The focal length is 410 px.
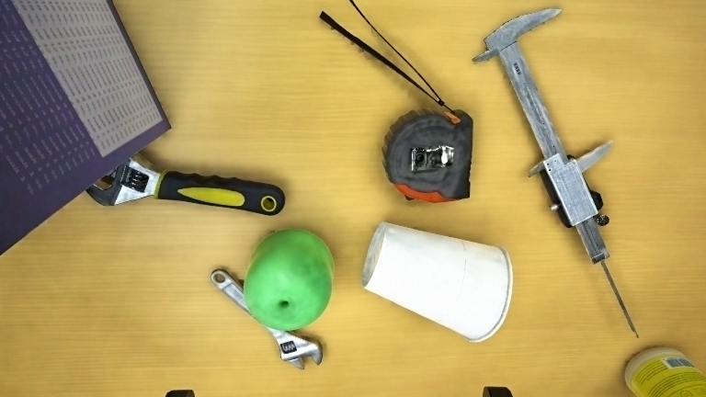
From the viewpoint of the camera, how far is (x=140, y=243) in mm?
378

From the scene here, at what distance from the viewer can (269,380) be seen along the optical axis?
45.6cm

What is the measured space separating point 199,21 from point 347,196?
0.181 meters

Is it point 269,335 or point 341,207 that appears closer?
point 341,207

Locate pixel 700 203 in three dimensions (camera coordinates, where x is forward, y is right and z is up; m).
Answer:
(0.388, 0.329, -0.005)

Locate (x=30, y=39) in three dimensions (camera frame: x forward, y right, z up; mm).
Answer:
(208, -163, 80)

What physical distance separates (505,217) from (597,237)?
0.283 ft

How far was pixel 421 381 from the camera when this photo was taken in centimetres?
46.7

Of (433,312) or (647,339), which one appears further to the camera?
(647,339)

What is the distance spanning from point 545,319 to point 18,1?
0.496 m

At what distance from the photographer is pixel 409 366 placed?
0.456 meters

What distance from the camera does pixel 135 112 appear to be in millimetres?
286

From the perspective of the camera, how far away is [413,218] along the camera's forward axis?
381 millimetres

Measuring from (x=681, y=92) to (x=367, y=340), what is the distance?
1.205ft

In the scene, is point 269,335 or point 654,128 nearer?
point 654,128

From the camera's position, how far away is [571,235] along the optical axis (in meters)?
0.396

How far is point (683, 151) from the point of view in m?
0.366

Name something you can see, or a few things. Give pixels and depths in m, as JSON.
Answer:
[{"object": "silver caliper", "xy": [557, 184], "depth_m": 0.358}, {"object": "silver adjustable wrench", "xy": [312, 346], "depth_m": 0.424}, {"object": "green apple", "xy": [275, 283], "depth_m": 0.325}, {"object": "white paper cup", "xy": [430, 268], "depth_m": 0.329}, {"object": "tape measure", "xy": [416, 162], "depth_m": 0.322}]
